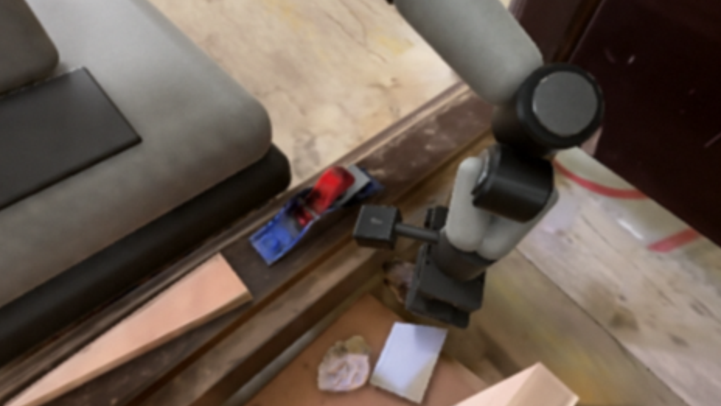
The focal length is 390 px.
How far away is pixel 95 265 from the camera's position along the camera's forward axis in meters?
0.394

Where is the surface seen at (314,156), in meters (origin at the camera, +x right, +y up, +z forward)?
(-0.077, 0.077, 0.638)

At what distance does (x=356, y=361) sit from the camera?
418 mm

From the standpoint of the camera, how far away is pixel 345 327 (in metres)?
0.457

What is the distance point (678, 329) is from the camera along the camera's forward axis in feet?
1.625

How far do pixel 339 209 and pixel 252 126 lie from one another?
133 millimetres

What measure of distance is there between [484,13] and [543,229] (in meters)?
0.382

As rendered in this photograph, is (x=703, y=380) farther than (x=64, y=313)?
Yes

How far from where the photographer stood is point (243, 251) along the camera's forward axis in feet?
1.428

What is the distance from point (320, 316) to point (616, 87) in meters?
0.464

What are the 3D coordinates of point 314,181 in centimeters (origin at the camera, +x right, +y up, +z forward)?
(-6.3, 2.9, 52.3)

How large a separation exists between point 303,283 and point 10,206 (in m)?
0.278

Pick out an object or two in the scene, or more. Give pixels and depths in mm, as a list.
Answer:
- white rectangular slab [407,360]: 424 mm
- tan wooden strip [159,318]: 368 mm

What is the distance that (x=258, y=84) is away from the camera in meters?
0.738

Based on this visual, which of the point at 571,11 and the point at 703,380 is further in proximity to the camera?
the point at 571,11

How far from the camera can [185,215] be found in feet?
1.432

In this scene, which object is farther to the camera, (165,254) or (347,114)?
(347,114)

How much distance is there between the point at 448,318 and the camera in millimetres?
392
